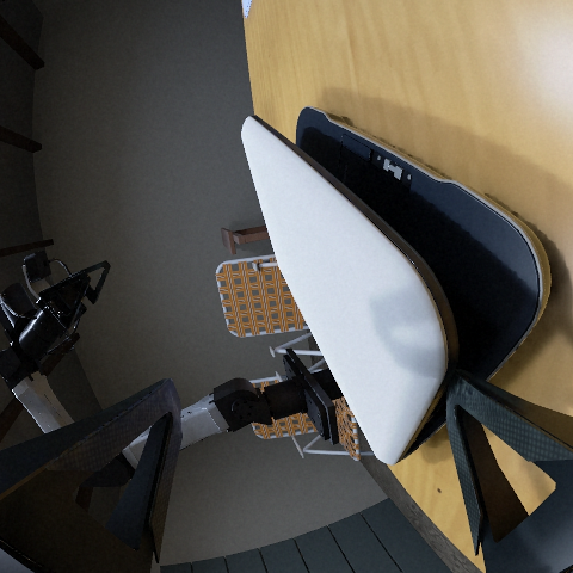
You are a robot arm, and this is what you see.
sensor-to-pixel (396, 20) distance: 0.131m.
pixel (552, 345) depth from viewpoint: 0.104m.
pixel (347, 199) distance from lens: 0.108m.
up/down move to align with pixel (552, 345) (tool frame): Up by 0.006m.
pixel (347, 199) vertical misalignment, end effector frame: Up by 0.057m.
